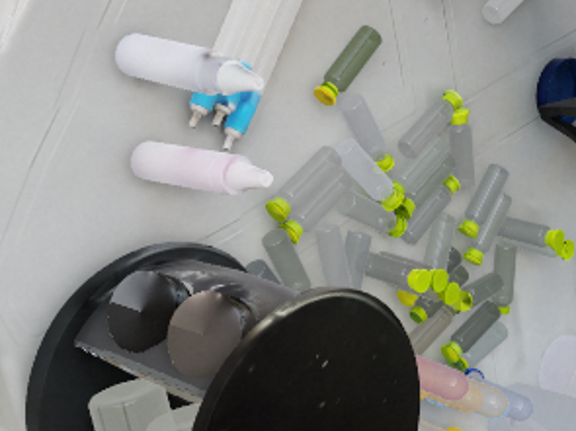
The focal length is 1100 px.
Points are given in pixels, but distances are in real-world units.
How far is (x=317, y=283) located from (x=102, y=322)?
204 mm

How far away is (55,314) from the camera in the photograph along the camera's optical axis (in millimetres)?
671

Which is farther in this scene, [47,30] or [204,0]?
[204,0]

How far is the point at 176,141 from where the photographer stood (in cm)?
70.4

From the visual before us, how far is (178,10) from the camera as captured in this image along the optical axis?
68.6cm

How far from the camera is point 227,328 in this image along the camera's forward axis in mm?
587

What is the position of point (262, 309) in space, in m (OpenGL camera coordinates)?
(-0.014, -0.052, -0.611)

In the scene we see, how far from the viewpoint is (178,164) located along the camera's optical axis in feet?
2.109

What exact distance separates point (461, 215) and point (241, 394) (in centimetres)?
39.1

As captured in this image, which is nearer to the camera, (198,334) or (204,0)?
(198,334)

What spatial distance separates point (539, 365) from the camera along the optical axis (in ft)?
3.387

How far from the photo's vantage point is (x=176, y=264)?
0.691 m

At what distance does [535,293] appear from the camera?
3.299 feet

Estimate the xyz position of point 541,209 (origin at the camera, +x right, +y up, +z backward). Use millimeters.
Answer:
(229, 5, -986)

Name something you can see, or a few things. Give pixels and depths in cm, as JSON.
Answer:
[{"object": "vial", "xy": [336, 275], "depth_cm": 79.2}, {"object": "blue lid", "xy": [571, 84], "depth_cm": 97.6}]

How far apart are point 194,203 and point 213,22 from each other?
0.118 meters

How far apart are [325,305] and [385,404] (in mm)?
91
